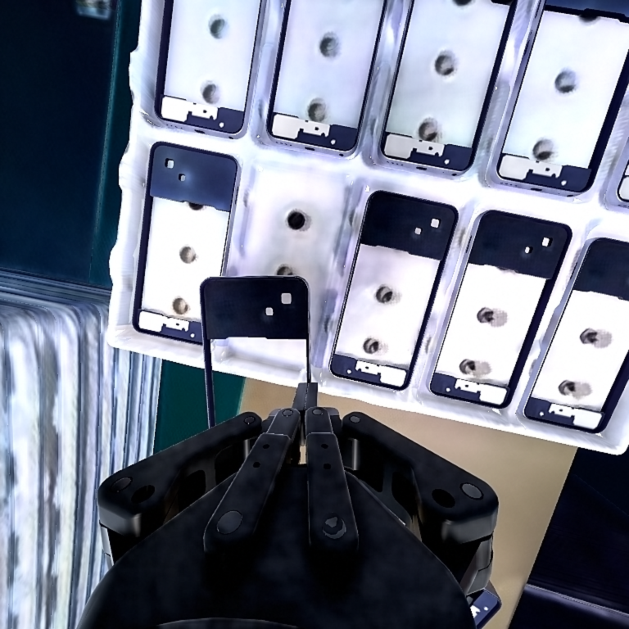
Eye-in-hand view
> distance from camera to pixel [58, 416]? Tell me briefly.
It's 17.7cm away.
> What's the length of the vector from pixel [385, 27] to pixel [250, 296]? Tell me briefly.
Just about 23.3cm.
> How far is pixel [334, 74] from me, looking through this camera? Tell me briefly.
Around 17.6cm.
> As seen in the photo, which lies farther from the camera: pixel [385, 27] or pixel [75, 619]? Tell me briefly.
Farther: pixel [75, 619]
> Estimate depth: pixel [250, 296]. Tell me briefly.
I'd estimate 15.0cm.
